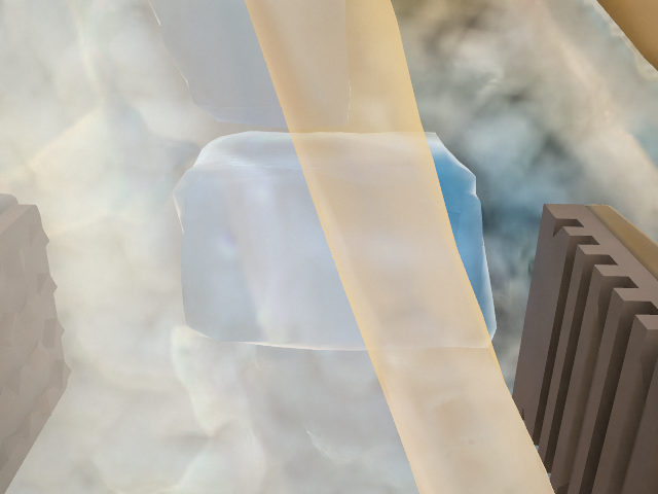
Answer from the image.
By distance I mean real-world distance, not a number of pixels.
Measure the spot at (549, 422) to the spot at (595, 61), straight line. Tell me briefly.
=> About 4.9cm.
Which is farther out, the spot at (549, 422) or the spot at (587, 39)? Answer in a sentence.
=> The spot at (587, 39) is farther.
Compute the depth of the spot at (595, 61) in camera coordinates. Tell me briefly.
=> Depth: 8.8cm.
Can you tell how far the spot at (637, 210) is from the camera? Tell me briefly.
=> Around 9.0cm.
The spot at (629, 183) — depth? Tell me briefly.
=> About 9.0cm from the camera.
